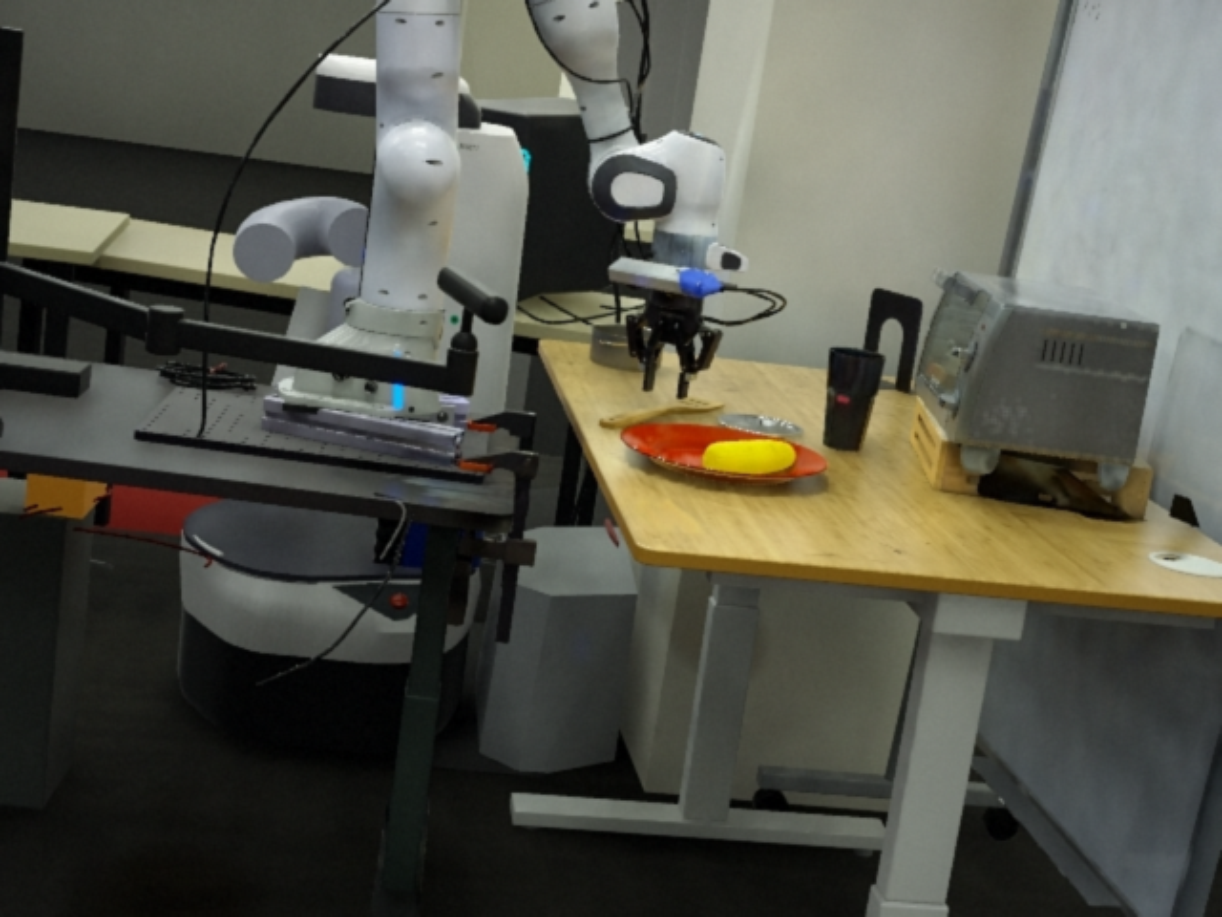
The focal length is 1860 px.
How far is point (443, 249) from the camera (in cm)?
249.4
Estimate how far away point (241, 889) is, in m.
2.82
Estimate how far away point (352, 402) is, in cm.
249.9
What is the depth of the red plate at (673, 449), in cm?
226.2
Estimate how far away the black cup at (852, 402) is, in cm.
263.3
